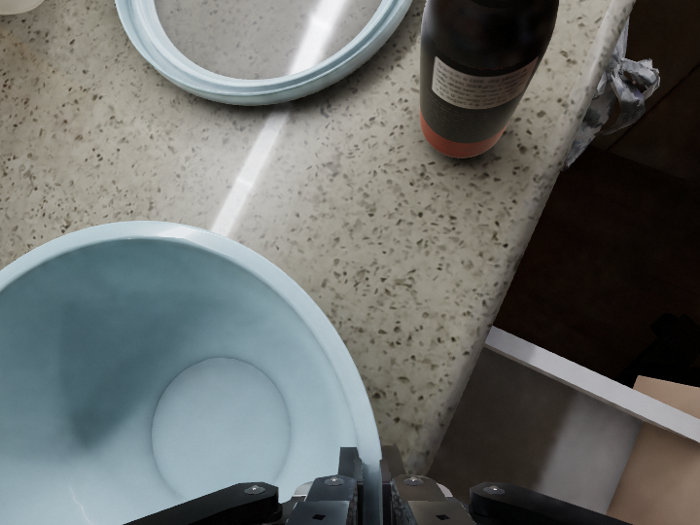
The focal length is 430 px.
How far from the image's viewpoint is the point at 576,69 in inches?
8.99

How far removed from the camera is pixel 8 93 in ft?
0.92

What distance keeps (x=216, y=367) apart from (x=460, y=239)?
0.15 metres

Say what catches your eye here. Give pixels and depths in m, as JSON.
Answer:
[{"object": "dark sauce bottle", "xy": [472, 59], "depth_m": 0.143}]

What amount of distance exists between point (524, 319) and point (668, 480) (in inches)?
31.46

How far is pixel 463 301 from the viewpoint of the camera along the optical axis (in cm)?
21.8

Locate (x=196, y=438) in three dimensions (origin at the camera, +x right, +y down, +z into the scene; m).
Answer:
(-0.080, 0.092, 0.223)

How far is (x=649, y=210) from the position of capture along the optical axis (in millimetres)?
1023

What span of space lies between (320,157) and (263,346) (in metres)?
0.11

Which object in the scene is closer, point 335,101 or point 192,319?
point 192,319

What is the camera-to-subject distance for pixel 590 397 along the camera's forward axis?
12.52 inches

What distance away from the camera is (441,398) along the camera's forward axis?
0.699 ft

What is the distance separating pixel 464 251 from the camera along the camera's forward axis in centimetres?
22.2

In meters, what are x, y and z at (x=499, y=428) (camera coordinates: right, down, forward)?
(0.115, 0.128, 0.325)

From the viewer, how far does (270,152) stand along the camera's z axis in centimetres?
24.7

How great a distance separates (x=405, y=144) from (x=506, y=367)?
0.650 feet

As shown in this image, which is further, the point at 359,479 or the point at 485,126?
the point at 485,126

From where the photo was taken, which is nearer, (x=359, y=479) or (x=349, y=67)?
(x=359, y=479)
